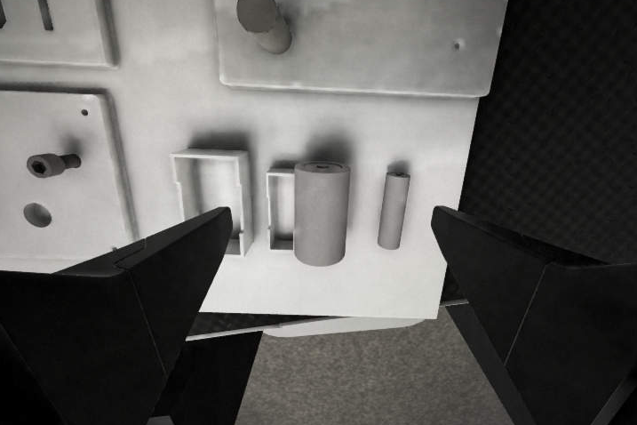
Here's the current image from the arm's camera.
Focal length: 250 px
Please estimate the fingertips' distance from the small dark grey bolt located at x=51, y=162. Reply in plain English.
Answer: My estimate: 6.3 in.
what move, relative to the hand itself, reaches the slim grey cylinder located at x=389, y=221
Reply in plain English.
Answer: To get to the slim grey cylinder located at x=389, y=221: 1.5 in right, 1.1 in down and 1.7 in forward.
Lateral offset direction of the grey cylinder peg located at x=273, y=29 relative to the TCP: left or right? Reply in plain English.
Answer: Left, as far as I can tell.
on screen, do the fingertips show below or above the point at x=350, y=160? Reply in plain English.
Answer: In the photo, the fingertips are below the point at x=350, y=160.
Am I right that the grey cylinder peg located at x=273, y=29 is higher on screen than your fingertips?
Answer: Yep.
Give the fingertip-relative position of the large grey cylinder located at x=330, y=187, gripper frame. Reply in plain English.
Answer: Travel 0.0 in left, 0.1 in up and 1.2 in forward.
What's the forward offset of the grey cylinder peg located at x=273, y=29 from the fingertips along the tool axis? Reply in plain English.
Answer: Approx. 0.9 in.
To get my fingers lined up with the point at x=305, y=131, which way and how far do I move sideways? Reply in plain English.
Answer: I'd say 0.6 in left.
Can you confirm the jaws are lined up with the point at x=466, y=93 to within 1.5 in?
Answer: Nope.
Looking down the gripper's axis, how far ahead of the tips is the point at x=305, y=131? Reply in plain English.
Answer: The point at x=305, y=131 is 2.6 in ahead.
